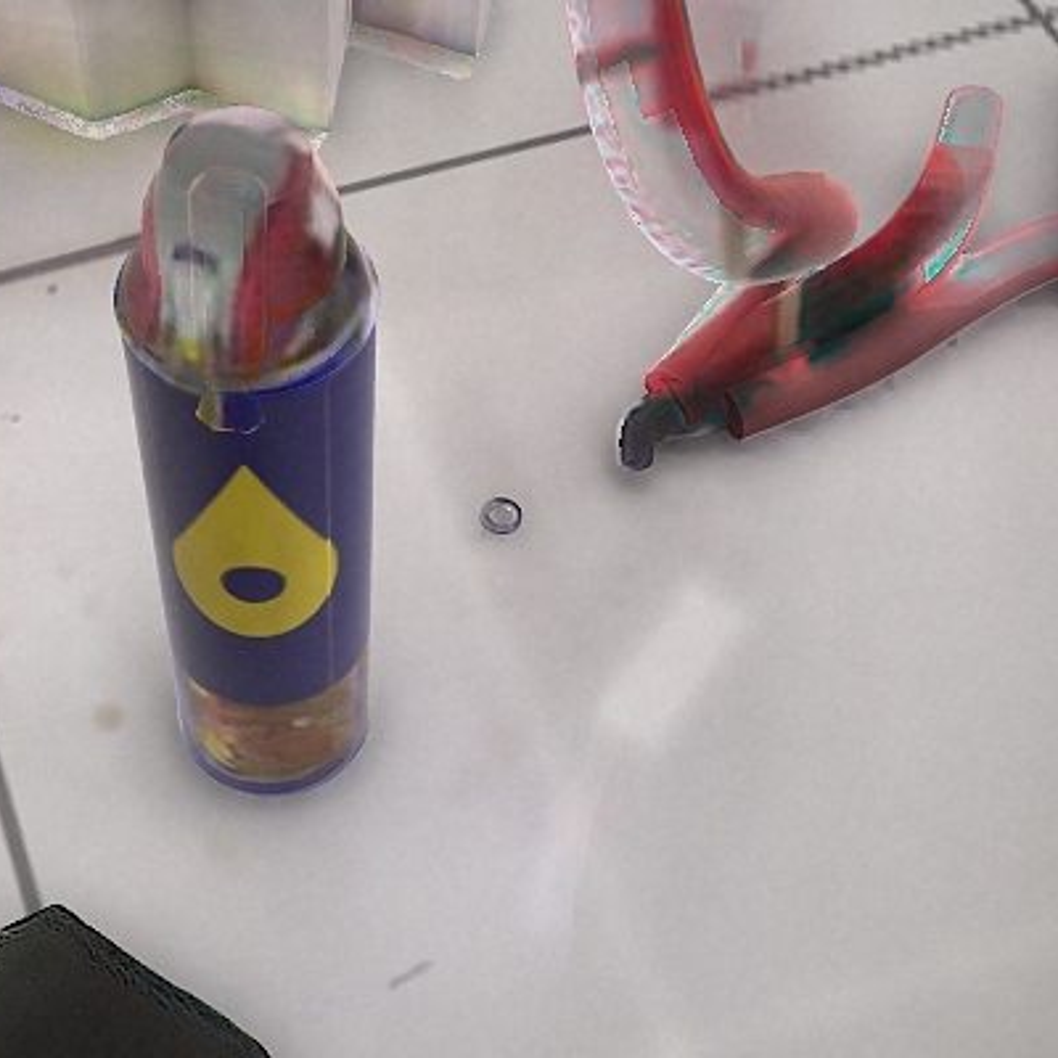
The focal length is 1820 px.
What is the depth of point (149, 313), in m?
0.331
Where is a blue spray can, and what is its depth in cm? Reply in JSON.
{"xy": [249, 517], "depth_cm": 36.2}
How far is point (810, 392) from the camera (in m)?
0.528
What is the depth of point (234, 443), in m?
0.343
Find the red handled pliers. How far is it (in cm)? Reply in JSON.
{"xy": [879, 331], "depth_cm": 53.7}
